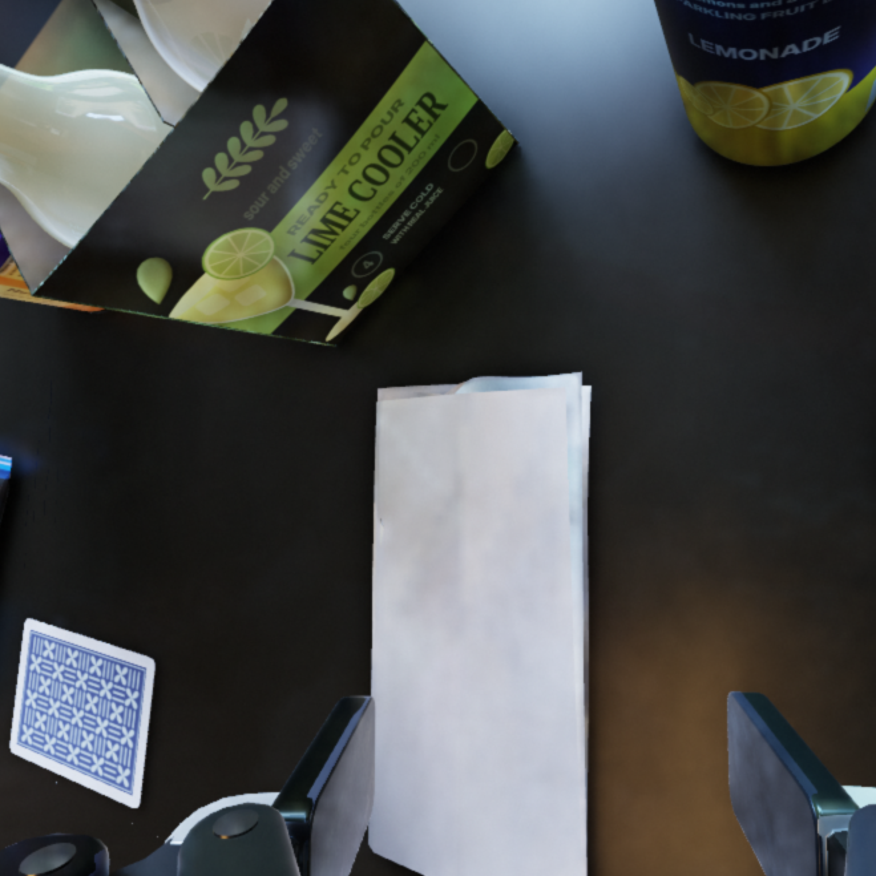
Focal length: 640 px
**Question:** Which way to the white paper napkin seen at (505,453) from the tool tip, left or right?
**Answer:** left

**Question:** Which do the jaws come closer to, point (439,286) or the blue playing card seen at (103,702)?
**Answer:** point (439,286)

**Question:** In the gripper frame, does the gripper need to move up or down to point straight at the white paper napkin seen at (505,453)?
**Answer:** up

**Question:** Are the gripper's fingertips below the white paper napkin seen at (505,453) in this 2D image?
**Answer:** yes

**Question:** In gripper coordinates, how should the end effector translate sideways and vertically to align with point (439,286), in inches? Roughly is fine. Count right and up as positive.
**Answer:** -1, 4

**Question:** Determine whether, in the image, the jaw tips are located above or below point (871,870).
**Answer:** above

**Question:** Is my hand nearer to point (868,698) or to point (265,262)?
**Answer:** point (868,698)

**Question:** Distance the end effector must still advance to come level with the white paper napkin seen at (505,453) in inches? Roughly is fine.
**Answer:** 3

